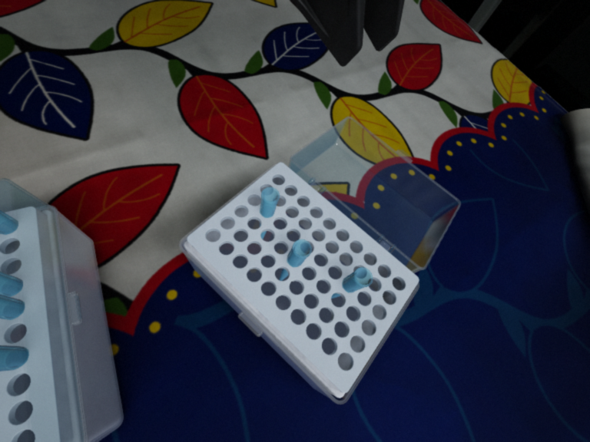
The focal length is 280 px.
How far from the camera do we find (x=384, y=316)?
0.153 meters

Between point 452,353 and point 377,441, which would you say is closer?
point 377,441

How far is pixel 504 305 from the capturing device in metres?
0.235

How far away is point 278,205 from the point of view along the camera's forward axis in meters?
0.232

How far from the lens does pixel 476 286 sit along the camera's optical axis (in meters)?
0.237

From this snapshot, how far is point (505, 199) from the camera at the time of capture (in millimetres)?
285

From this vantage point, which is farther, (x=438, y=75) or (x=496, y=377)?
(x=438, y=75)

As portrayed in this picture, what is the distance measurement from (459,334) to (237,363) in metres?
0.167

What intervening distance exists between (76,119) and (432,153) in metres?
0.331

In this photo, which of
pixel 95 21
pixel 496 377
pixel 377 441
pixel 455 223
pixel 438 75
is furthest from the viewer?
pixel 438 75

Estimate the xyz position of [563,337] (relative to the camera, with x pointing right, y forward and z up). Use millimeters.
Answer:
(220, 232, -95)

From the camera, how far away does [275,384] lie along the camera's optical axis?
182mm

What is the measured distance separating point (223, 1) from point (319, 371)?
0.404 metres

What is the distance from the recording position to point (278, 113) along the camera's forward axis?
0.279 metres

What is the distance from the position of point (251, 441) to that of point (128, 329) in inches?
4.01

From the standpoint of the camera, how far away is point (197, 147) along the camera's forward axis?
0.246 m

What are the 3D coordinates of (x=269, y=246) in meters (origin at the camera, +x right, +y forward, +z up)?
(-0.014, 0.157, -0.014)

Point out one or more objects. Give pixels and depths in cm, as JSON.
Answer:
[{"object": "white pipette tip holder", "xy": [382, 203], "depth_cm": 24.5}]
